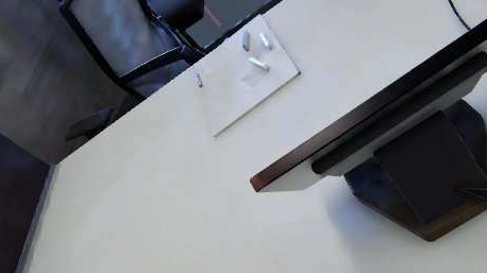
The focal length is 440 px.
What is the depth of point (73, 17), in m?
1.252
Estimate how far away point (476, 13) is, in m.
0.614
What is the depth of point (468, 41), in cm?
32.6
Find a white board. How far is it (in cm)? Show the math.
Pixel: (227, 91)
Edges: (204, 100), (280, 43)
Apparent size = sqrt((280 - 204)**2 + (100 - 43)**2) = 95 px
Physical size ~ 19.2 cm
Distance = focal length * physical size / apparent size = 440 * 19.2 / 95 = 88.9 cm
